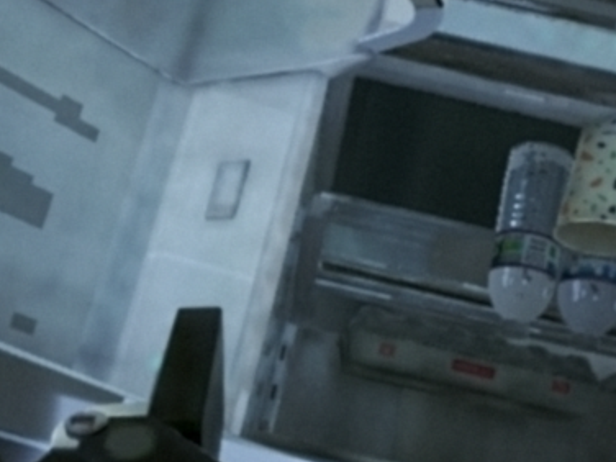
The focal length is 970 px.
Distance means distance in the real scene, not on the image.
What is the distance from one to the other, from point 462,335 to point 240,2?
1.928ft

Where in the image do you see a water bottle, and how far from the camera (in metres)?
[521,285], 0.916 metres

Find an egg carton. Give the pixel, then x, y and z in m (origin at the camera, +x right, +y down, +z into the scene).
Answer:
[500, 366], at (0.205, 0.144, 1.027)

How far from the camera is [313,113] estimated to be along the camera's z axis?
0.494m

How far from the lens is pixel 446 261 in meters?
1.276

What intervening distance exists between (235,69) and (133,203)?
9.1 cm

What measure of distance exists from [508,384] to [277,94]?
2.017 feet

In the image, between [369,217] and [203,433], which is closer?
[203,433]

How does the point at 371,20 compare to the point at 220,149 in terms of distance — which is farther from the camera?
the point at 220,149

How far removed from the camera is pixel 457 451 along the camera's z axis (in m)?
1.189

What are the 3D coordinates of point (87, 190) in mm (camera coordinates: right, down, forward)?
(-114, -21, 506)

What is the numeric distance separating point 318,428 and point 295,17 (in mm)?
778

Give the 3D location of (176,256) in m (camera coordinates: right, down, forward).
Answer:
(-0.068, 0.013, 0.504)

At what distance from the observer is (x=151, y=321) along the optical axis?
19.51 inches

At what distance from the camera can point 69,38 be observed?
0.503 m

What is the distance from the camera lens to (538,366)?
1032 millimetres

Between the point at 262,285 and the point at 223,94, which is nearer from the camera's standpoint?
the point at 262,285

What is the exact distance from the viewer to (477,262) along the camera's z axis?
1268mm

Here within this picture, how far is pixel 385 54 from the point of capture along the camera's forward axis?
0.881 metres
